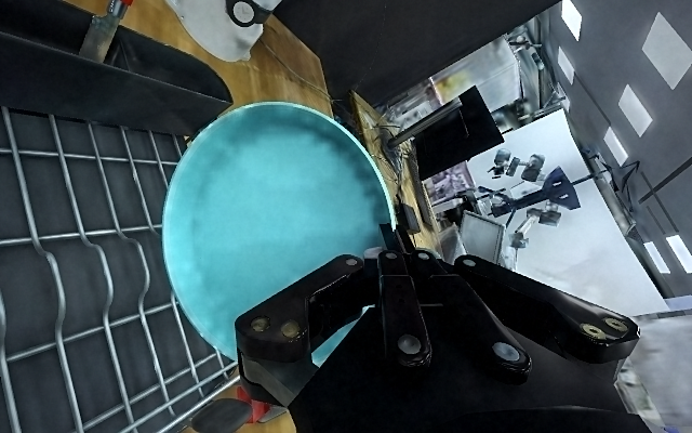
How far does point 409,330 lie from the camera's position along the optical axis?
0.252 ft

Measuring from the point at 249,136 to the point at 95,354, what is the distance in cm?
25.5

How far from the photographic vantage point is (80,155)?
29.0 cm

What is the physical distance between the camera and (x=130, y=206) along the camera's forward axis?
1.057ft

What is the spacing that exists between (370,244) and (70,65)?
28.1cm

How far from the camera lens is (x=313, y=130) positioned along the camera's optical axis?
197 mm

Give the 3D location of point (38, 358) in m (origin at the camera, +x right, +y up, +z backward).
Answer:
(-0.258, -0.119, -0.233)

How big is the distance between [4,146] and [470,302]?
398 millimetres

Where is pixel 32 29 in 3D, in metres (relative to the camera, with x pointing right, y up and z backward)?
(-0.265, 0.158, -0.236)

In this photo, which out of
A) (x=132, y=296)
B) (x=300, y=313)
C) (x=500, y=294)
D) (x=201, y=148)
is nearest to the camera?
(x=300, y=313)

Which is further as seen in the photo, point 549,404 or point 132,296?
point 132,296

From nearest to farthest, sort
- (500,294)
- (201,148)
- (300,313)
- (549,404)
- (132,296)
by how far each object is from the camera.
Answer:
(549,404) → (300,313) → (500,294) → (201,148) → (132,296)

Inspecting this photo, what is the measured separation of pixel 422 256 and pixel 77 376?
326mm

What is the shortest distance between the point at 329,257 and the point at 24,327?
267 mm

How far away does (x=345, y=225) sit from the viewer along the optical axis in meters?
0.192

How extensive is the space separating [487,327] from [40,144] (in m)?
0.406

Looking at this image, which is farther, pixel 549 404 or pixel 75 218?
pixel 75 218

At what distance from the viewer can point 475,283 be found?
118 mm

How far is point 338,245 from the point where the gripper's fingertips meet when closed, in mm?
39

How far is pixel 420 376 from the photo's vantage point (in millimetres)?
69

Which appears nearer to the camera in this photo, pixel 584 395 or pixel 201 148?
pixel 584 395

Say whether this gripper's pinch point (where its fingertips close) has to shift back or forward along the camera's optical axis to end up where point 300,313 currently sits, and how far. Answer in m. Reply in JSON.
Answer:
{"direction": "back", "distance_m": 0.083}

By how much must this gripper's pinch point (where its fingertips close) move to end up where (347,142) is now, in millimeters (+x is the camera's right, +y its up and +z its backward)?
(-26, 62, -9)

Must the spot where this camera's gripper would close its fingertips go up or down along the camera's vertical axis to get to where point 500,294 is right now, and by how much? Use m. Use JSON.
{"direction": "down", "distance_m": 0.019}

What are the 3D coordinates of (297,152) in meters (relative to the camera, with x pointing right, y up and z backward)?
(-0.035, 0.047, -0.203)

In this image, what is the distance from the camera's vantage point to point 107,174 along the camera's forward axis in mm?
313

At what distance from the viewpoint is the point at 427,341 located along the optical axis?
2.88 inches
